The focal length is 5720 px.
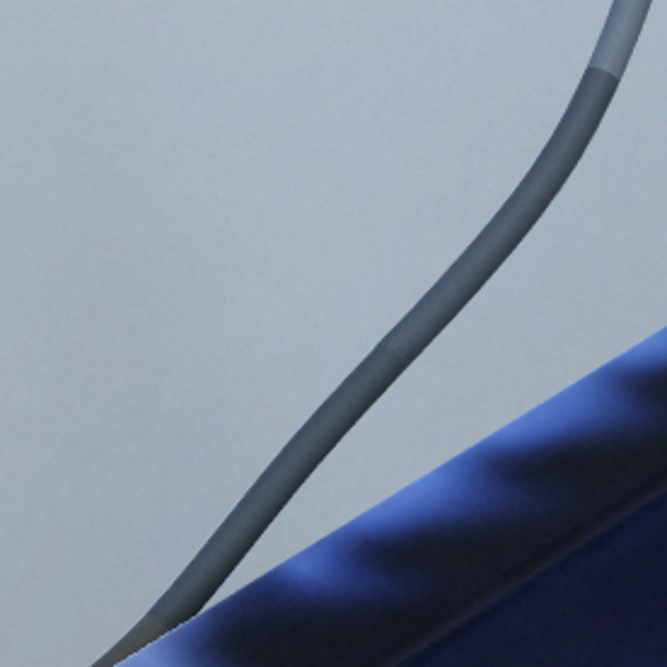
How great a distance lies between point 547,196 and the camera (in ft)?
1.827

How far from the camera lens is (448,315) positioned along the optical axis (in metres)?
0.551

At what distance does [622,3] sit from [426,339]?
4.0 cm

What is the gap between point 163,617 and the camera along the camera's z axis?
533 mm

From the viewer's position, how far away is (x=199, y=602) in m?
0.535

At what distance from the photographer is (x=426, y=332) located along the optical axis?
1.804 feet

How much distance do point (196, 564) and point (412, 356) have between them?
3.1cm

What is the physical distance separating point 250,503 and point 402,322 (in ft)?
0.081

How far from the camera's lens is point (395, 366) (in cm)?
54.8

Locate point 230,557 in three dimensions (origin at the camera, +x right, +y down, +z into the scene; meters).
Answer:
(-0.010, 0.021, 0.537)

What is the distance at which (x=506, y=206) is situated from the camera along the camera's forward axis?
556mm

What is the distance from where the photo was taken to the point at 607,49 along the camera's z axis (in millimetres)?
561

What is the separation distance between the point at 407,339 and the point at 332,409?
0.035 feet

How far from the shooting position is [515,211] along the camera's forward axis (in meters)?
0.555

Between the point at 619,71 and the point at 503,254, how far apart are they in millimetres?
23

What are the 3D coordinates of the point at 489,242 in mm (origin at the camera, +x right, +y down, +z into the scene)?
(15, -9, 554)

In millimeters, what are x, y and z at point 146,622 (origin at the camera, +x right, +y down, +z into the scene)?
(-17, 27, 533)
